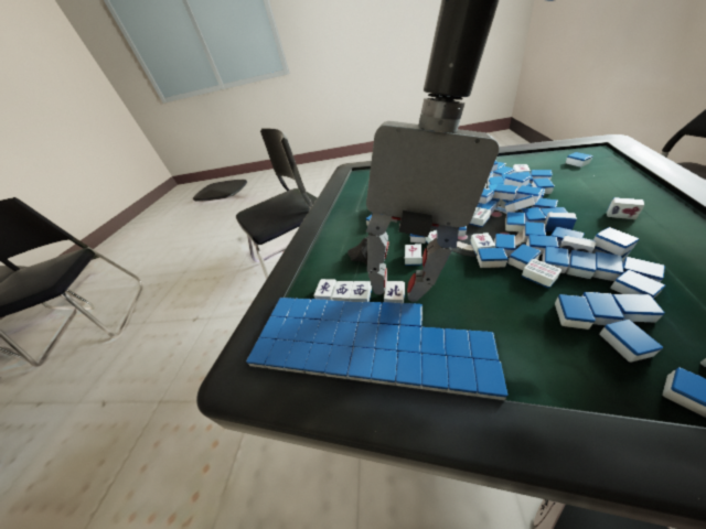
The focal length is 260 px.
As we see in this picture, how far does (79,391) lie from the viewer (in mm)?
1399

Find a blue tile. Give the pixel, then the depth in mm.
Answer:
(631, 338), 334 mm

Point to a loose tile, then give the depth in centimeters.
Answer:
[577, 268], 43.7 centimeters

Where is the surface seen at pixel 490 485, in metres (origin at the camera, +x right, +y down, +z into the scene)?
(0.165, 0.265, 0.307)

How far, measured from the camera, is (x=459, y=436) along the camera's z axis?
301 mm

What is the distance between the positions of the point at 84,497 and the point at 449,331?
1.598 m

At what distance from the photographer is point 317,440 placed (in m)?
0.337

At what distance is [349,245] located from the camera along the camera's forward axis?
638 millimetres

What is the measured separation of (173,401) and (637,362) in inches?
64.76

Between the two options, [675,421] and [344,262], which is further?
[344,262]

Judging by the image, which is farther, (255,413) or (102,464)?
(102,464)

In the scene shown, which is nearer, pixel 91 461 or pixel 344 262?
pixel 344 262

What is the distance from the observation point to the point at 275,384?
39.0 centimetres

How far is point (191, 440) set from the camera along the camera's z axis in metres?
1.105

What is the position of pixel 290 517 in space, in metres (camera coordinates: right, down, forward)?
(-0.210, 0.853, 0.862)

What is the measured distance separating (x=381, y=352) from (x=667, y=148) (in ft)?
5.636

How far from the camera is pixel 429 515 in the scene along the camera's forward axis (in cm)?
80.6

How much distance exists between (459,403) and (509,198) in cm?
50.4

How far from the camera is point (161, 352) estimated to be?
1503 millimetres
